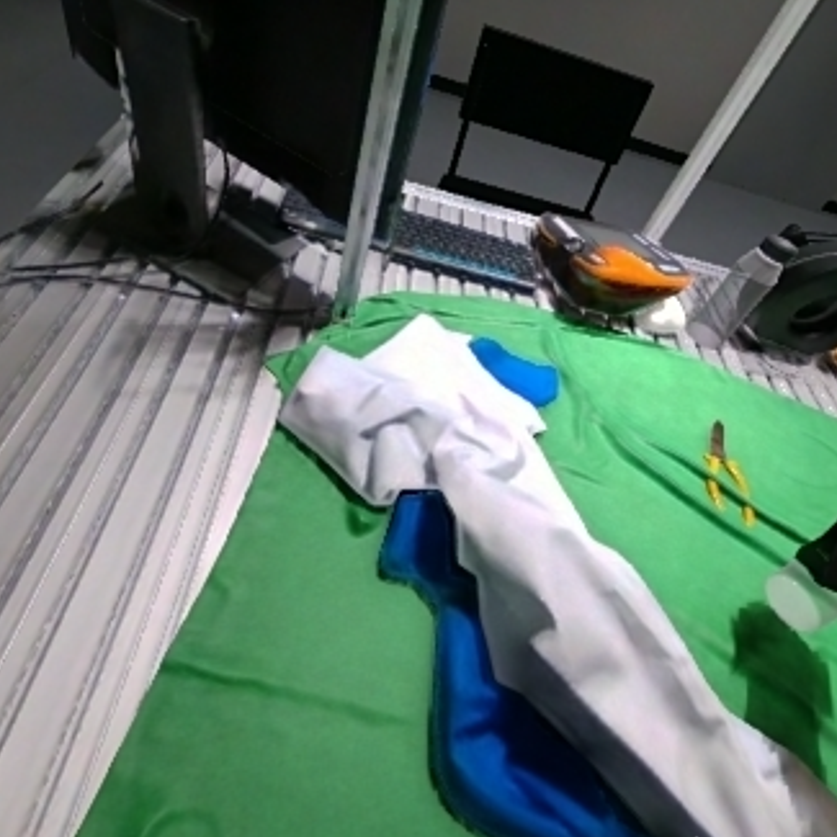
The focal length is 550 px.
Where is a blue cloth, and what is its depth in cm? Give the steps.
Location: (477, 750)
Opposite edges: (442, 787), (548, 721)
Size in pixels = sqrt((548 - 442)**2 + (787 - 721)**2) = 125 px
Real size ~ 11.0 cm
Distance = focal length * real size / size in pixels = 550 * 11.0 / 125 = 48.4 cm
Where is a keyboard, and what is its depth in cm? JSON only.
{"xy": [413, 238], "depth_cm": 93.3}
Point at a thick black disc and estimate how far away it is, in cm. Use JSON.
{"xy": [822, 318], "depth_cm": 104.7}
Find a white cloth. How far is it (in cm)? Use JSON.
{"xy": [560, 593], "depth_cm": 52.7}
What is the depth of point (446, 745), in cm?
45.8
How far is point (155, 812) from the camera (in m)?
0.390
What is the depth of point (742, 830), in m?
0.471
